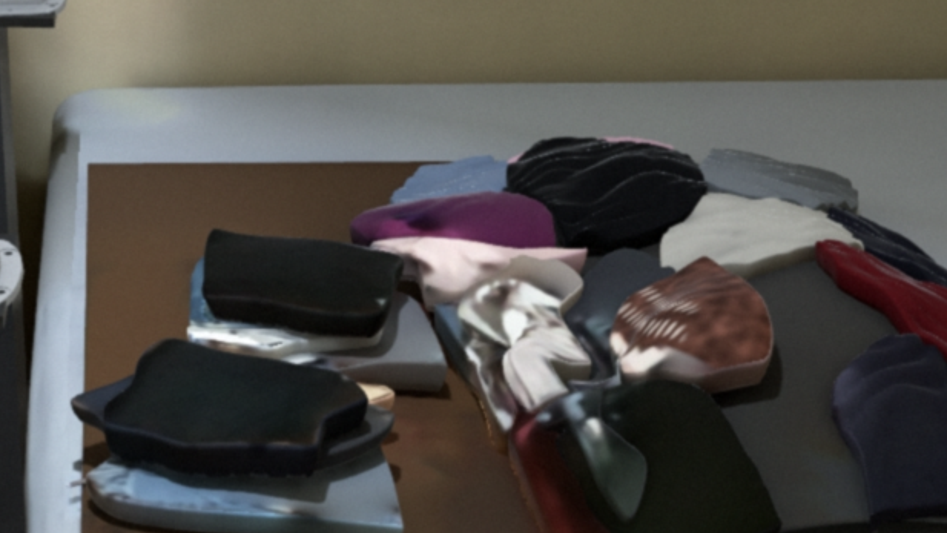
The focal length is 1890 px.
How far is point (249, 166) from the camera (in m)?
2.619
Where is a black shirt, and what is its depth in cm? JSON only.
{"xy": [692, 486], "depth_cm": 184.6}
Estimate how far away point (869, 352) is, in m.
2.017
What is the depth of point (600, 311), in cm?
216.6
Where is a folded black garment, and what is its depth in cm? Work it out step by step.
Location: (289, 435)
Endpoints: (118, 394), (337, 439)
Span in the image = √((337 - 118)² + (439 - 394)²) = 224 px
Real span ≈ 23.2 cm
Distance from the camera = focal length · real span / span in the image = 1890 · 23.2 / 224 = 195.8 cm
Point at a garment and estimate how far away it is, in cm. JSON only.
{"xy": [914, 410], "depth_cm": 196.6}
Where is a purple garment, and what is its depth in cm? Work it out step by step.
Location: (436, 214)
Endpoints: (355, 218), (552, 220)
Span in the image = √((552 - 355)² + (220 - 218)²) = 197 px
Real span ≈ 23.7 cm
Distance from the camera = focal length · real span / span in the image = 1890 · 23.7 / 197 = 227.4 cm
